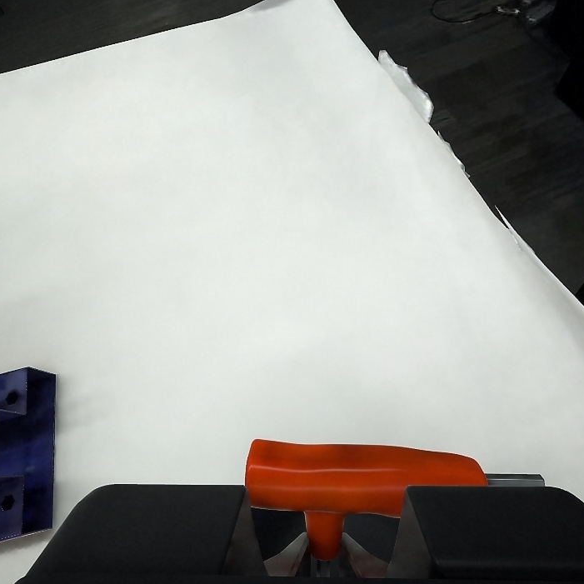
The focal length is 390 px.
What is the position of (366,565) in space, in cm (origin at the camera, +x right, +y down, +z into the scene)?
(1.8, 6.5, 9.1)

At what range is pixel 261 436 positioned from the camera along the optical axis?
0.307m

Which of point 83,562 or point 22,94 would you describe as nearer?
point 83,562

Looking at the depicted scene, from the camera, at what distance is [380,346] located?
0.320 m

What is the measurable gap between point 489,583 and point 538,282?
319 millimetres

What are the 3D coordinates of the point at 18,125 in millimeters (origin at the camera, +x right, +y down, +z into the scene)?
(-339, -207, 488)

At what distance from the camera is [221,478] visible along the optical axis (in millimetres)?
299

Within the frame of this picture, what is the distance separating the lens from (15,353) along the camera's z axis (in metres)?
0.364

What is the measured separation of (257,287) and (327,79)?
269 mm

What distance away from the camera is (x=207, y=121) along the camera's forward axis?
0.450 m

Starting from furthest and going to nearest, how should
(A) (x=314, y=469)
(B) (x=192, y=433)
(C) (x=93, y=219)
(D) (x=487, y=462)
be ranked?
(C) (x=93, y=219)
(B) (x=192, y=433)
(D) (x=487, y=462)
(A) (x=314, y=469)

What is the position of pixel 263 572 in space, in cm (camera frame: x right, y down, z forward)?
(-0.4, 4.1, 5.6)

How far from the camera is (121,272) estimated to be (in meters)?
0.384

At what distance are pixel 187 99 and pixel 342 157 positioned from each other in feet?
0.699

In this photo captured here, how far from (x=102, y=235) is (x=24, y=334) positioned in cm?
11.9

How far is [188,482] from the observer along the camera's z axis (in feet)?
0.987

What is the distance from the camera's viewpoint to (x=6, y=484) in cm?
28.5

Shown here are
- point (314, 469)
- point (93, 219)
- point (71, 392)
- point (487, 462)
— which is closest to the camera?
point (314, 469)

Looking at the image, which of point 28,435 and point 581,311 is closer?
point 581,311

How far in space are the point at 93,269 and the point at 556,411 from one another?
414 mm

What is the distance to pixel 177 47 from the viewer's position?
502 millimetres

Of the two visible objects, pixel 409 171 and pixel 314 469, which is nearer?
pixel 314 469
